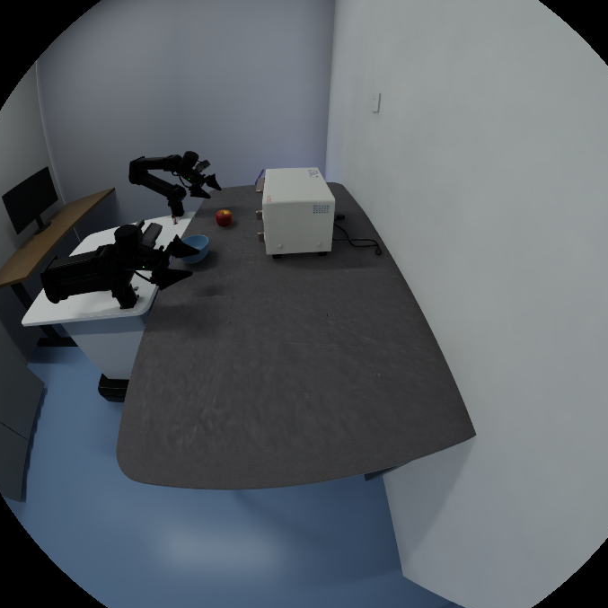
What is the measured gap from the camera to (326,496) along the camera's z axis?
0.903 m

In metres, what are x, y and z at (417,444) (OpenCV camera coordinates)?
(0.210, 0.266, 0.402)

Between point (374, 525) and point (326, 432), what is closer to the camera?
point (326, 432)

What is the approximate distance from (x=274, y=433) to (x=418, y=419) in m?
0.280

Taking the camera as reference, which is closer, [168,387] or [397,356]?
[168,387]

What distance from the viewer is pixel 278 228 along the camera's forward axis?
0.713 m

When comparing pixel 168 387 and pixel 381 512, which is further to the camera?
pixel 381 512

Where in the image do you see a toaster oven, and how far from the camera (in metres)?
[292, 206], 0.667 metres

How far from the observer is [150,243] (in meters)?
0.510

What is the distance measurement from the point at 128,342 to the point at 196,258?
1.724 ft

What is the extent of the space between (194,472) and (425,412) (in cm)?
45.9

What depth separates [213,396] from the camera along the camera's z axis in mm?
479

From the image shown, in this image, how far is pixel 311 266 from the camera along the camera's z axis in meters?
0.779

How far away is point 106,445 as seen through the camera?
3.178 ft

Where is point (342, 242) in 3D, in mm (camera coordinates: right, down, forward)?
(135, -215, 878)

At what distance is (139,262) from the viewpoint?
1.779 feet

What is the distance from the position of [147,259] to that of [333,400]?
0.536 metres

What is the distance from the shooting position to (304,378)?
1.684 feet
